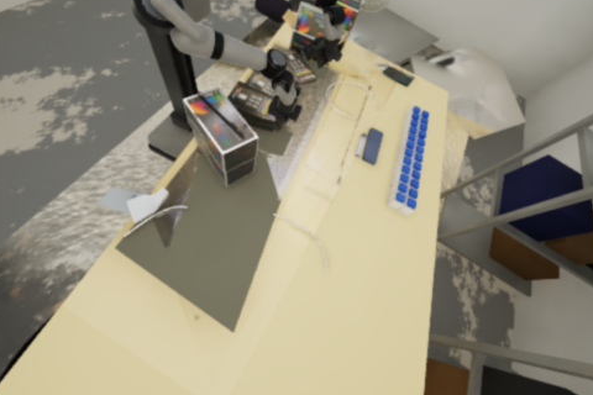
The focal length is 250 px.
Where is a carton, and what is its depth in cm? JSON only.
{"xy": [225, 143], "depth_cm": 60.0}
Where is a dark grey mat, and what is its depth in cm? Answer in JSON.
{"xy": [189, 253], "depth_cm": 65.9}
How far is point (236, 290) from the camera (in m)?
0.65
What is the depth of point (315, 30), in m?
1.01
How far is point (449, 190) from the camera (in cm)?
182.2
